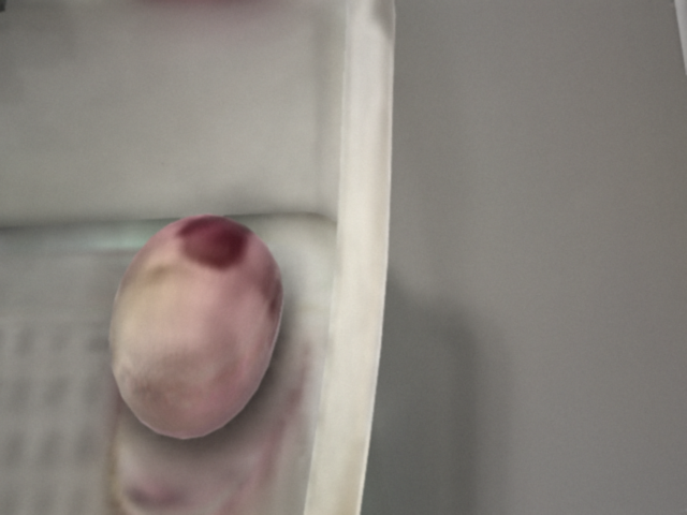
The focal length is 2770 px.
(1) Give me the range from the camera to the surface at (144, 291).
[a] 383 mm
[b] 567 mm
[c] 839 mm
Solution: [b] 567 mm
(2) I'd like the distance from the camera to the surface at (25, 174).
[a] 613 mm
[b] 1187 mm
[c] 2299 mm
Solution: [a] 613 mm
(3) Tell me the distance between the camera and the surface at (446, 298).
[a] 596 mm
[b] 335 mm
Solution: [a] 596 mm
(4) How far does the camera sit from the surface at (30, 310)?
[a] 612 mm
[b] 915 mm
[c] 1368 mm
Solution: [a] 612 mm
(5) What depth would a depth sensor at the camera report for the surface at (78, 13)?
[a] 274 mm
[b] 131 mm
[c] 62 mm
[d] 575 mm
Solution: [d] 575 mm
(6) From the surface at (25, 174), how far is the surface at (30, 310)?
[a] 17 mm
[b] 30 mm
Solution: [b] 30 mm
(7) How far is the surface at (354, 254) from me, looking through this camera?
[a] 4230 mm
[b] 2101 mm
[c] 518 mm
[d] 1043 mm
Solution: [c] 518 mm
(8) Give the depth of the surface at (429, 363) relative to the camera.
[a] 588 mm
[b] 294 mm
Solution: [a] 588 mm
